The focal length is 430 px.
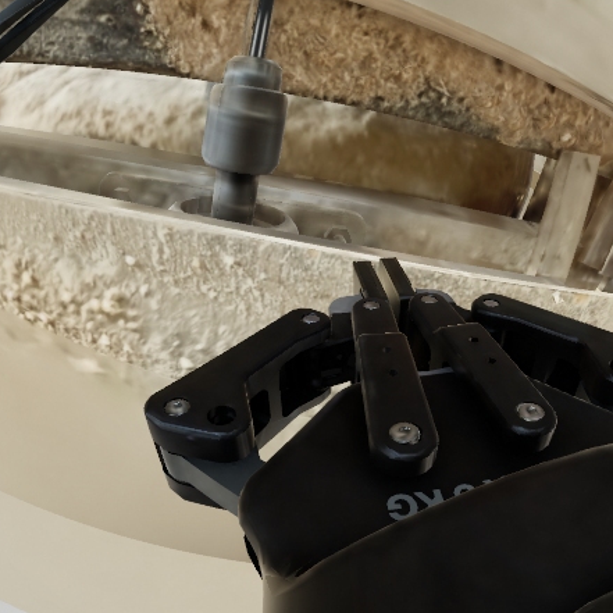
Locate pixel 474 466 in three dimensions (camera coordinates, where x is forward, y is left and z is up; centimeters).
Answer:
(7.2, -3.0, -3.0)

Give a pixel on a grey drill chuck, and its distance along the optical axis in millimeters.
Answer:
(248, 89), 230 millimeters

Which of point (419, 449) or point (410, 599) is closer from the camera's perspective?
point (410, 599)

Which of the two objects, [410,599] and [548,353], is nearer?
[410,599]

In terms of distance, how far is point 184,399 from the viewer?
0.09m

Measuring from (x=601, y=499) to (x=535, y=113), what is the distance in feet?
1.21

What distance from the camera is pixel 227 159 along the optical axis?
0.25m

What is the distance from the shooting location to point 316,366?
0.394ft

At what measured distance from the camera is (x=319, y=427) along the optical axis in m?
0.09

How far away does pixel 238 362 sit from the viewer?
0.10m

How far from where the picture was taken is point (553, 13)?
216mm

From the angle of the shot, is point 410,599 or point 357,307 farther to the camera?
point 357,307

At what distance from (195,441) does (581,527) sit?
0.224 feet

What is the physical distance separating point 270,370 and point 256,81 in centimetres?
20.1

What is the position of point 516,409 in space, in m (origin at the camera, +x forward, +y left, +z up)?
(0.076, -0.040, -0.022)

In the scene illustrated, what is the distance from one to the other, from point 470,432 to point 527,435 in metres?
0.01

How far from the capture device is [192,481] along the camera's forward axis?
87 millimetres

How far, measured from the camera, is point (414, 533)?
0.04m
